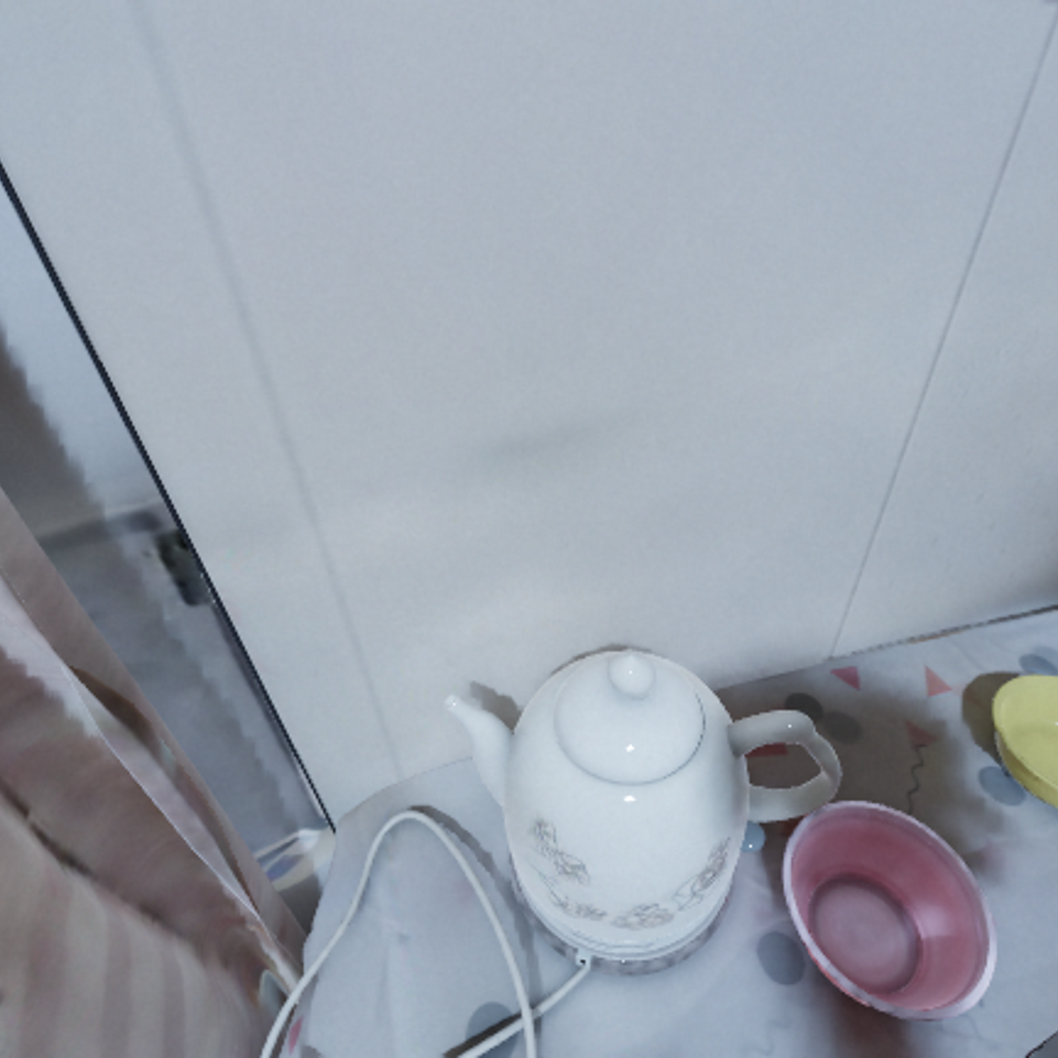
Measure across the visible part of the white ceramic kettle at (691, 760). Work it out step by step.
Actual size ≈ 18.0 cm
Edge pixels: (509, 841), (800, 712)
Size in the image = √((800 − 509)² + (841 − 712)²) = 318 px
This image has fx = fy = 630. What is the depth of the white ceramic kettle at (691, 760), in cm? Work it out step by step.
Distance = focal length × actual size / size in the image = 630 × 18.0 / 318 = 35.7 cm
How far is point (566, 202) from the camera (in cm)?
28.6
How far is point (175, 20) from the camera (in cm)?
21.2
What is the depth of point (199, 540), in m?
0.323
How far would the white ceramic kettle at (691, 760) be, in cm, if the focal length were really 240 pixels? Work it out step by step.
Distance = focal length × actual size / size in the image = 240 × 18.0 / 318 = 13.6 cm
